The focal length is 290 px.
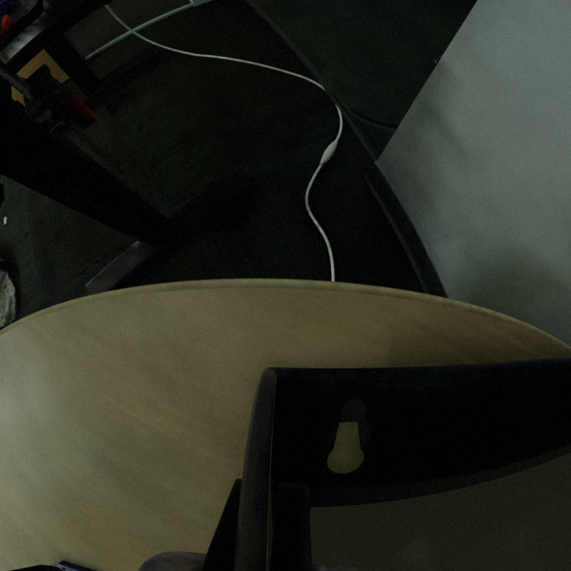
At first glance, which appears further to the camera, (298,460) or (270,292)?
(270,292)

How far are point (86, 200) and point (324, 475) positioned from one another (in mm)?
540

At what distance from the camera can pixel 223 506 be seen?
0.098 m

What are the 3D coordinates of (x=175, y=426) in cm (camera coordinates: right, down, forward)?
(-4.4, 5.5, 10.1)

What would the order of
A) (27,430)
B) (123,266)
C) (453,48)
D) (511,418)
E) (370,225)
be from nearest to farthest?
(511,418)
(27,430)
(453,48)
(123,266)
(370,225)

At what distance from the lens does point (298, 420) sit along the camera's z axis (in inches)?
2.84

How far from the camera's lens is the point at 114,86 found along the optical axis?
3.023ft

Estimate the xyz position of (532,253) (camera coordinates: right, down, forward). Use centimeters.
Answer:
(42.7, -6.4, 37.8)

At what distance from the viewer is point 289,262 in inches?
33.54

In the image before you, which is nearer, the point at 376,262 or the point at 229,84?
the point at 376,262

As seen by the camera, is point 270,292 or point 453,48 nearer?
point 270,292

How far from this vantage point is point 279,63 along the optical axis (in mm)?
919

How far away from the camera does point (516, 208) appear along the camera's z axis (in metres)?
0.377

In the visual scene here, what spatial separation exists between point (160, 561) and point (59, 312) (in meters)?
0.115

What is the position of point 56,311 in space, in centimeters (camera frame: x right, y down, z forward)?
(-10.5, 1.0, 10.5)

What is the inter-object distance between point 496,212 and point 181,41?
138.5 cm

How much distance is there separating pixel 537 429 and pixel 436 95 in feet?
1.873

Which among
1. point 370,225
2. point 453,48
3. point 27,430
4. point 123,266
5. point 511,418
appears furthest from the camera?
point 370,225

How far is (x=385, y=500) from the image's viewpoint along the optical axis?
70 mm

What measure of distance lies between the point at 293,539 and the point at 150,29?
1753 millimetres

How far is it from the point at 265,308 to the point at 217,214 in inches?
32.20

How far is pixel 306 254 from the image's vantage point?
85.4 cm

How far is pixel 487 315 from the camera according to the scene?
0.344 ft
